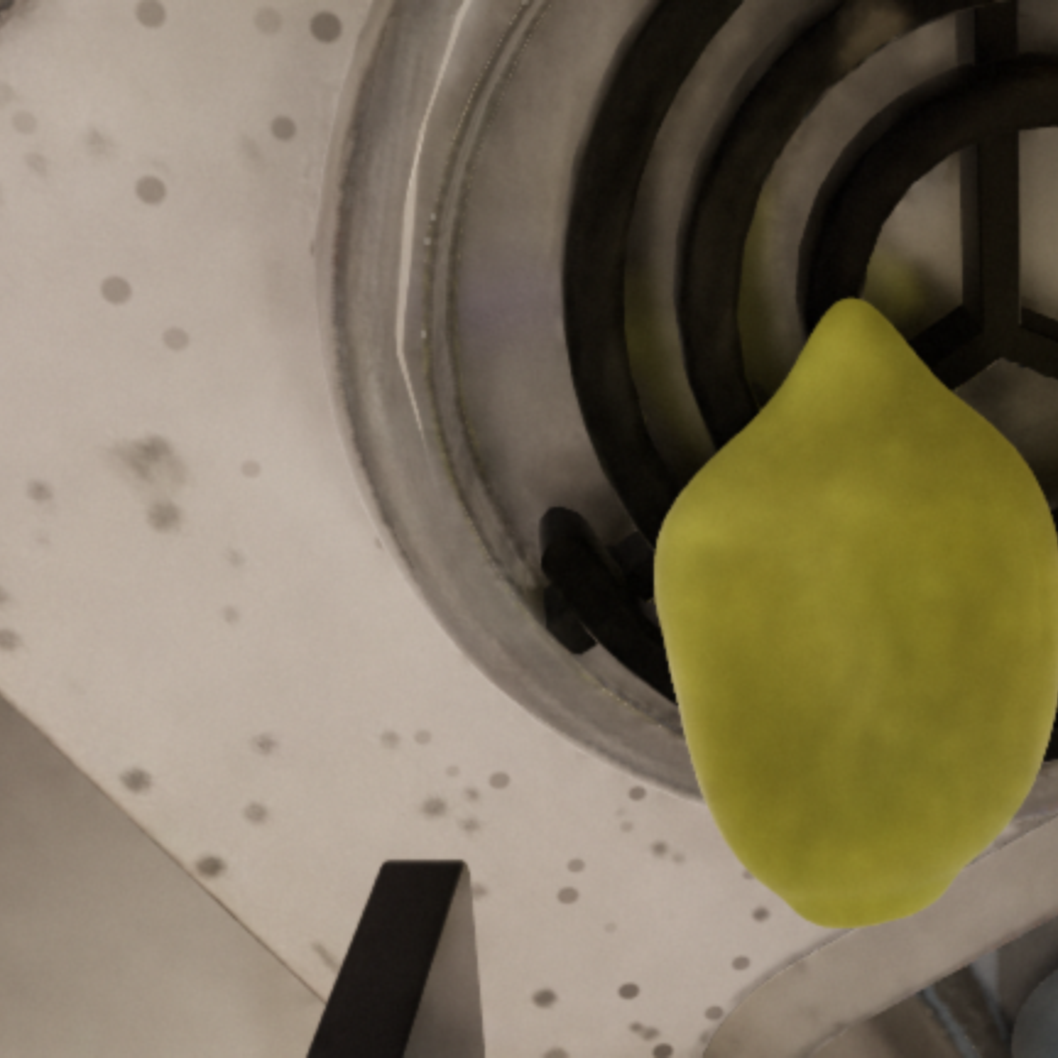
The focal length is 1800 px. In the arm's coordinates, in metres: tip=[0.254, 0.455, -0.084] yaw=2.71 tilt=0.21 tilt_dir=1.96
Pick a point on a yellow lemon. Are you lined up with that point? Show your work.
Yellow lemon: pixel (831, 611)
Going straight down, the gripper lands at: (839, 849)
Gap right in the picture ≈ -0.001 m
Gap up in the picture ≈ 0.025 m
Picture right, in the arm's axes = (cos(yaw), sin(yaw)) = (cos(2.71), sin(2.71)) = (-0.908, 0.418)
Picture up, in the arm's axes = (-sin(yaw), cos(yaw)) = (-0.418, -0.908)
Move = gap right × picture right + gap up × picture up = -0.001 × (-0.908, 0.418) + 0.025 × (-0.418, -0.908) = (-0.010, -0.023) m
Goal = tip + move = (0.254, 0.455) + (-0.010, -0.023) = (0.244, 0.432) m
Distance to move = √((-0.010)² + (-0.023)²) = 0.025 m
Lined up (within 0.02 m)? 0.025 ≥ 0.02, so no
